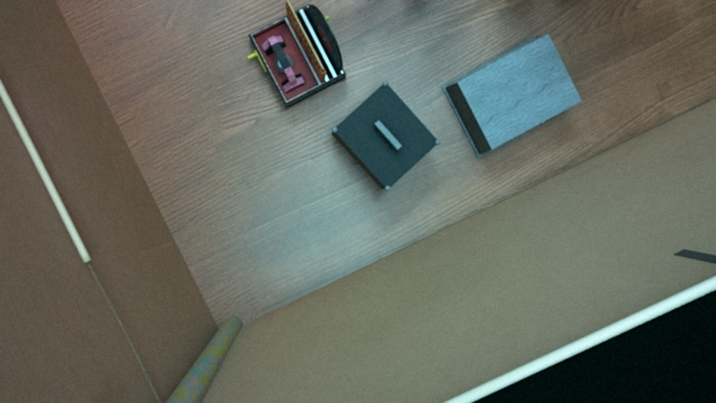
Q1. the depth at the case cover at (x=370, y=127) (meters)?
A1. 1.076m

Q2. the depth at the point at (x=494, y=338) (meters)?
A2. 0.549m

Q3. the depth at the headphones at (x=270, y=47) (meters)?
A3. 1.112m

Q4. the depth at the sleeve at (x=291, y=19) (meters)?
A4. 1.052m

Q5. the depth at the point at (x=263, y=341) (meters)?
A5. 0.961m

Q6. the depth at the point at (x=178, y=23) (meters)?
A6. 1.142m

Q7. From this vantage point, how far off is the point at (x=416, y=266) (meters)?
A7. 0.985m

